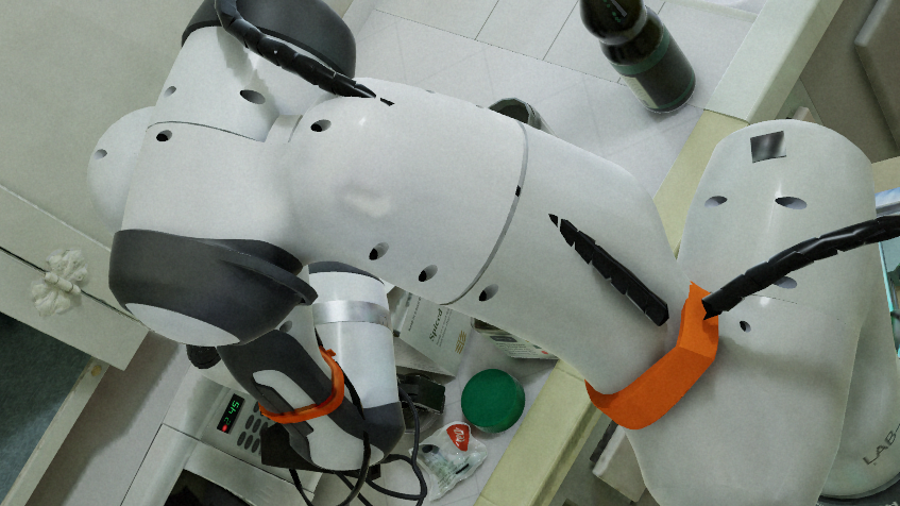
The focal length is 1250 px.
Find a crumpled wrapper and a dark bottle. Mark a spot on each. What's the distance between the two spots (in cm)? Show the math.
Crumpled wrapper: at (436, 454), depth ≈ 134.7 cm
Dark bottle: at (620, 39), depth ≈ 124.3 cm
Gap across the image ≈ 45.9 cm
Depth gap = 134.7 - 124.3 = 10.4 cm
Total distance = √(gap across the image² + depth gap²) = √(45.9² + 10.4²) = 47.1 cm
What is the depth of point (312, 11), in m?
0.713
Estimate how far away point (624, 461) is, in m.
1.385
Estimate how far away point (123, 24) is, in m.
1.032
